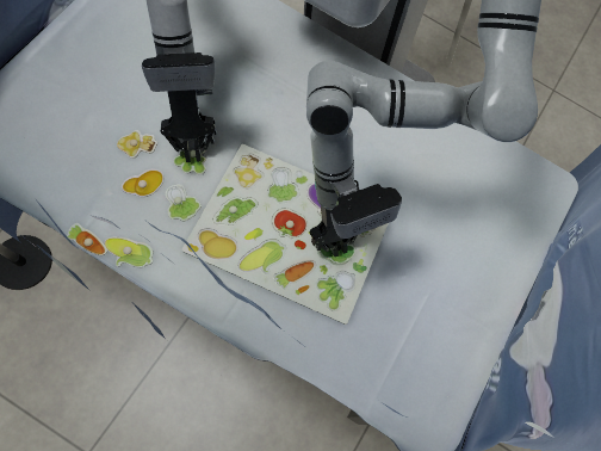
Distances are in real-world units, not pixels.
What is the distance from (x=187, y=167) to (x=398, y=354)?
48.4cm

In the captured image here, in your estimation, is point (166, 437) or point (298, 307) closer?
point (298, 307)

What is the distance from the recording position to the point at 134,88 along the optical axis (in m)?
1.06

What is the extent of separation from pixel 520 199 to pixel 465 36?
48.65 inches

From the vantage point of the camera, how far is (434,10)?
207.6 cm

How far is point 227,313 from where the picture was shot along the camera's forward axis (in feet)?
3.05

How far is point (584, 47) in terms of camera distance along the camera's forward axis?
205.6 cm

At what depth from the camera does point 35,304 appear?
1665 mm

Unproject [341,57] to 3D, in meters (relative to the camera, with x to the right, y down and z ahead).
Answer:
(0.082, -0.331, 1.102)

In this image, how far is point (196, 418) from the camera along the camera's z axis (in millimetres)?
1580

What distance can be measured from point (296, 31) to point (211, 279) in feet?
1.71

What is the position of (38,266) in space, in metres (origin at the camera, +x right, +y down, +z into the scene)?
(-0.743, 0.117, 1.688)

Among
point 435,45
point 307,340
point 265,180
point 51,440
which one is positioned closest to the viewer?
point 307,340

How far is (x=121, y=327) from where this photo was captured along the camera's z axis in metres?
1.65

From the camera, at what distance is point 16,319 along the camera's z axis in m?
1.65

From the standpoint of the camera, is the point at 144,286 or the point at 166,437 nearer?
the point at 144,286

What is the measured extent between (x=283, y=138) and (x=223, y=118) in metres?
0.12
